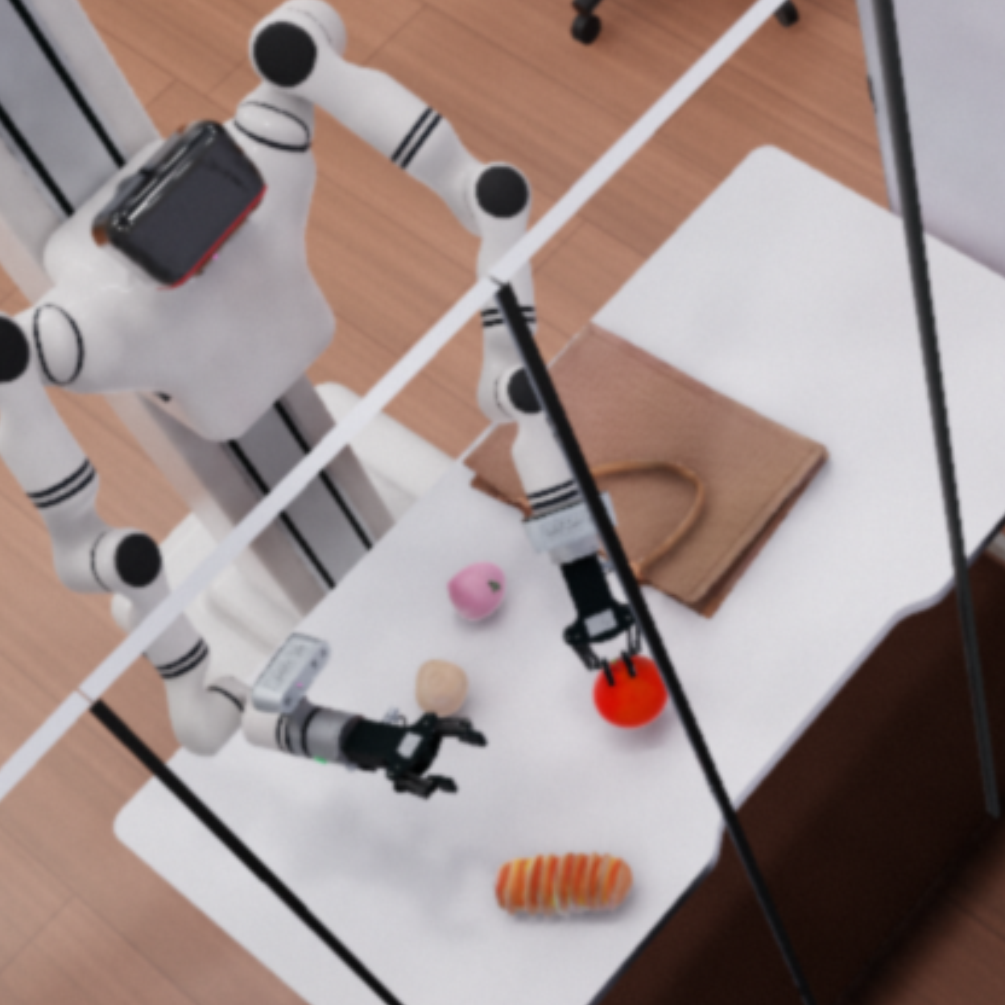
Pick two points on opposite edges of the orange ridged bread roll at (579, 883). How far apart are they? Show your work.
Physical size: about 15.2 cm
Opposite edges: (495, 887), (632, 881)
Size in the image = sqrt((632 - 495)^2 + (887 - 881)^2) = 137 px
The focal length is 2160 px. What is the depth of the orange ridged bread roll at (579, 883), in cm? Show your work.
Distance = focal length * physical size / size in the image = 2160 * 15.2 / 137 = 239.6 cm
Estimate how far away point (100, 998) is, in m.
3.222
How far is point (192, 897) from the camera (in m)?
2.454
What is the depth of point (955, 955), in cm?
307.7
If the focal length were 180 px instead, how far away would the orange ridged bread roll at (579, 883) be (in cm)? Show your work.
Distance = focal length * physical size / size in the image = 180 * 15.2 / 137 = 20.0 cm
